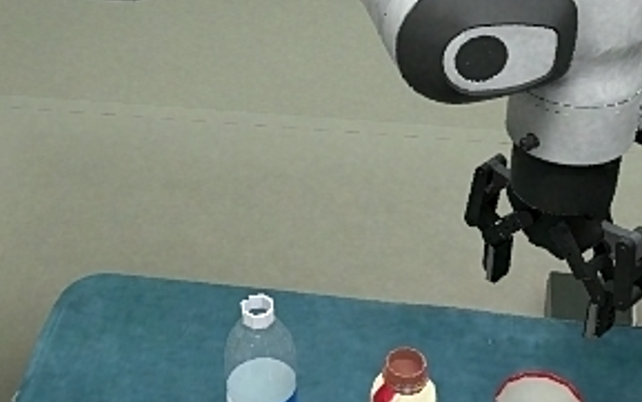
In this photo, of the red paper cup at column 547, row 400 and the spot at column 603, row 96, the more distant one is the red paper cup at column 547, row 400.
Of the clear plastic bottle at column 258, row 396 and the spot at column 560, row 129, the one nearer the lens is the spot at column 560, row 129.
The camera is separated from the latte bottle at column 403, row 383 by 999 millimetres.
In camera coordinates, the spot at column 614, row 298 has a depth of 858 millimetres.
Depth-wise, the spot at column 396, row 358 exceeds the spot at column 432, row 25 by 312 millimetres.
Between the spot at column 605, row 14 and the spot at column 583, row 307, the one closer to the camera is the spot at column 605, row 14.
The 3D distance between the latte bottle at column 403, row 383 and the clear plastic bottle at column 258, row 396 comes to 120 millimetres.
